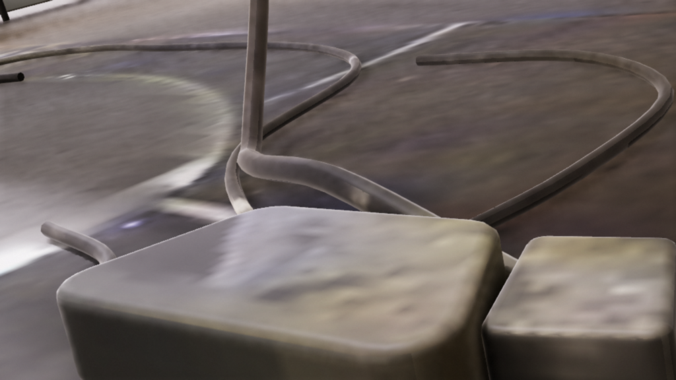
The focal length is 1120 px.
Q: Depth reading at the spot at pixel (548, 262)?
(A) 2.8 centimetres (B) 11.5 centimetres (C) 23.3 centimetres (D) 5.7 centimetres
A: C
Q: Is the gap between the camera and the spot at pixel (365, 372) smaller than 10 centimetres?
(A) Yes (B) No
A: B
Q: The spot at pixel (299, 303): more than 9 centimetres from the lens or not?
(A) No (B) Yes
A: B
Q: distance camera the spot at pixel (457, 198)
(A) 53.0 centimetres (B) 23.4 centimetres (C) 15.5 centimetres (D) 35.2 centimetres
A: D
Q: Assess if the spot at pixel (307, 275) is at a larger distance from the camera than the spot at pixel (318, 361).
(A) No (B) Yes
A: B
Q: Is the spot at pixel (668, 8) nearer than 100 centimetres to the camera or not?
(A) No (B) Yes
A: B
